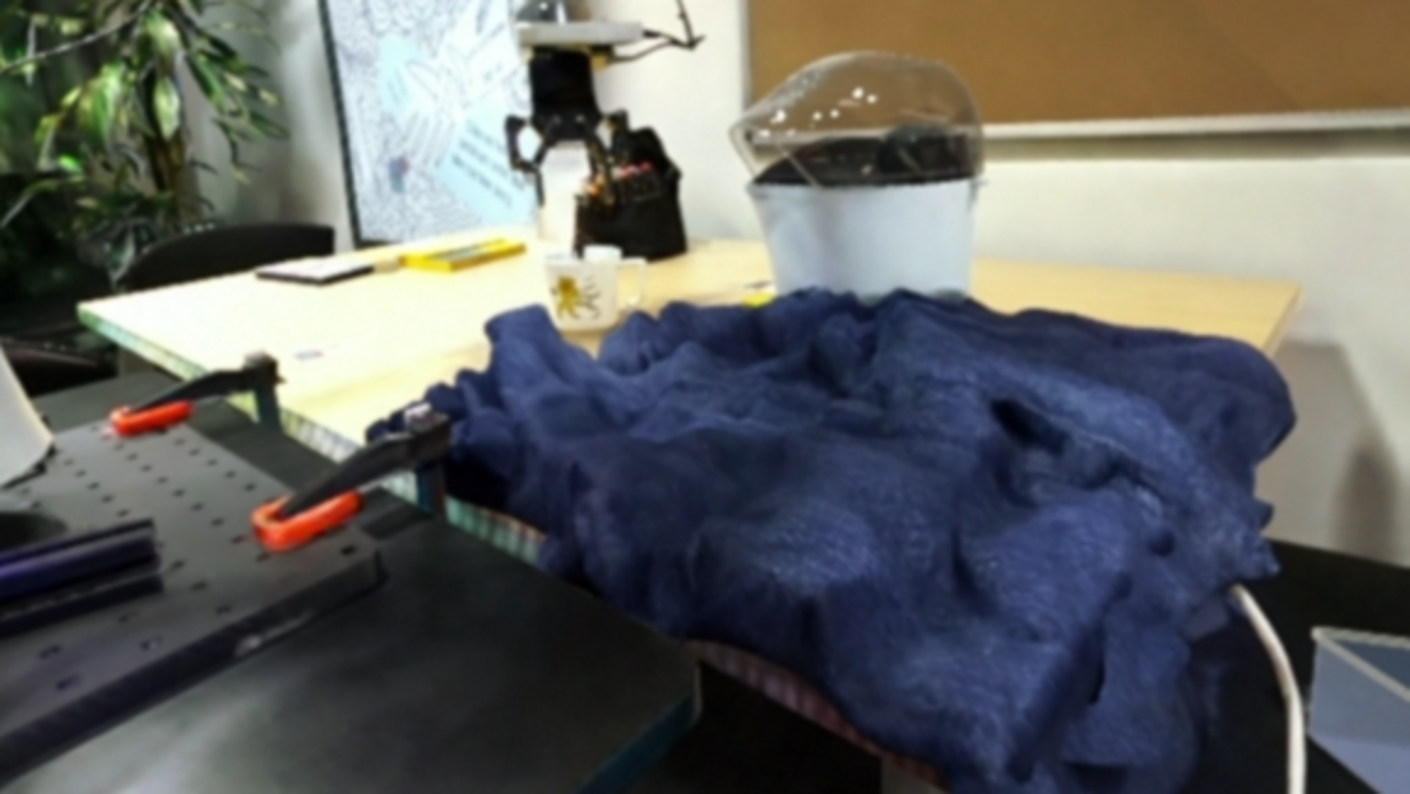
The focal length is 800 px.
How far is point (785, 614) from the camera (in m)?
0.340
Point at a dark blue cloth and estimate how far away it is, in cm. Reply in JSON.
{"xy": [665, 484], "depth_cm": 40.0}
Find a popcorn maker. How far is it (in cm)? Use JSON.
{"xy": [832, 228], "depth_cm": 57.0}
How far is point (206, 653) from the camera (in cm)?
29.0
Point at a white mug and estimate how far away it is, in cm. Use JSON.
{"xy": [587, 287], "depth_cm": 91.8}
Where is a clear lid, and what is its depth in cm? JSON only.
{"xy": [893, 91], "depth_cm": 54.6}
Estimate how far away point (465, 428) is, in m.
0.510
